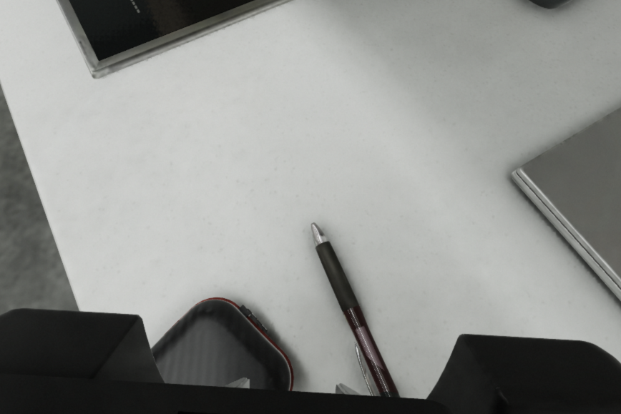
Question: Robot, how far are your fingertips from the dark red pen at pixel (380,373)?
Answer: The fingertips are 7.9 cm from the dark red pen at pixel (380,373).

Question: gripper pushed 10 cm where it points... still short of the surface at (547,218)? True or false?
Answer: true

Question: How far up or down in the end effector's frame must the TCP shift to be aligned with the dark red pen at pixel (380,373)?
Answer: In the gripper's own frame, the vertical correction needed to align with the dark red pen at pixel (380,373) is 4.1 cm down.

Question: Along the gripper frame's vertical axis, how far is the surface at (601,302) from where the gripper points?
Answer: The up/down move of the end effector in its own frame that lines it up with the surface at (601,302) is 2.2 cm down.

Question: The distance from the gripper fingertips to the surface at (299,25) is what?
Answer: About 29.4 cm straight-line.

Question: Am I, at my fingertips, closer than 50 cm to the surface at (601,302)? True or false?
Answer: true

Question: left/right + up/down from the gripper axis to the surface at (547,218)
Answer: You'd go 17.2 cm to the right and 2.4 cm up.

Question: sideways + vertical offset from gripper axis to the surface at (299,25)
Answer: Aligning the claw with the surface at (299,25) in the gripper's own frame takes 0.3 cm to the left and 15.6 cm up.

